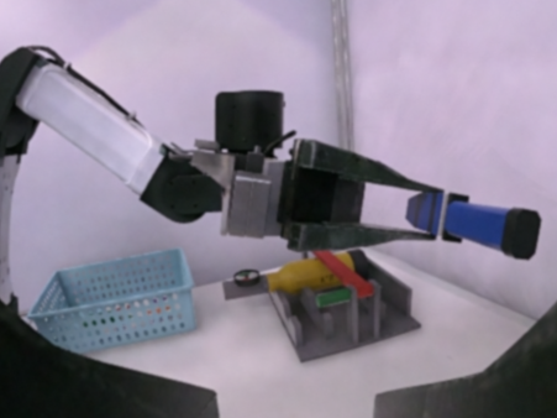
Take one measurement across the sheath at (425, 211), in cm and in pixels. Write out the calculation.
Actual size ≈ 3.2 cm
Edges: (422, 231), (429, 193)
Apparent size = sqrt((429 - 422)^2 + (231 - 193)^2) = 39 px
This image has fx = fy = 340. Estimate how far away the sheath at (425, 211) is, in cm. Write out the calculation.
Depth = focal length * actual size / apparent size = 340 * 3.2 / 39 = 27.9 cm
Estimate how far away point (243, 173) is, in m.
0.21
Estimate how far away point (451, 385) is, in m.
0.04
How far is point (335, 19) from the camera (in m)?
0.78
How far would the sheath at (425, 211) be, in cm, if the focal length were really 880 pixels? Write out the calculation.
Depth = focal length * actual size / apparent size = 880 * 3.2 / 39 = 72.2 cm
